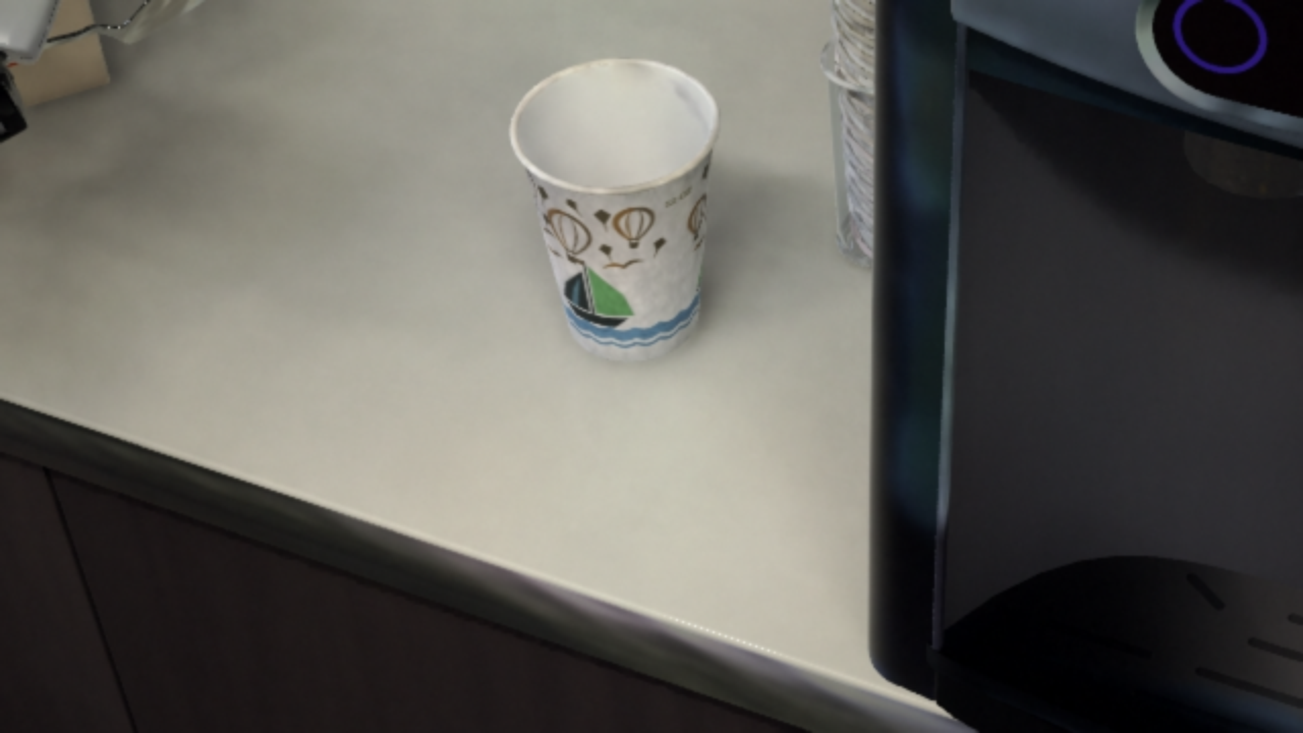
[request] Planning a pinch grasp on the single paper cup located at (591, 196): how wide is it? [cm] Reply in plain English.
[reply] The estimated width of the single paper cup located at (591, 196) is 7.5 cm.
[request] How long do you think the single paper cup located at (591, 196) is? [cm] Reply in plain English.
[reply] In real life, the single paper cup located at (591, 196) is about 13.2 cm long.
